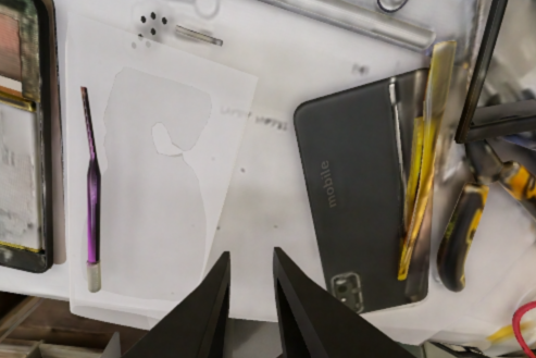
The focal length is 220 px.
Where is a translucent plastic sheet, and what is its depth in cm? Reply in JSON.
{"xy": [175, 110], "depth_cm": 11.0}
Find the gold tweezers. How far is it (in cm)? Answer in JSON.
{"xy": [445, 58], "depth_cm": 10.5}
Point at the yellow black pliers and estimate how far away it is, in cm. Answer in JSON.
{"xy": [486, 159], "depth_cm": 12.6}
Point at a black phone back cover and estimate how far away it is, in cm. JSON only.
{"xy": [343, 186], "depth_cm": 13.5}
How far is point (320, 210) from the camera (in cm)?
14.1
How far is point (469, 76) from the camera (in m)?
0.11
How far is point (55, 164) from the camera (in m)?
0.13
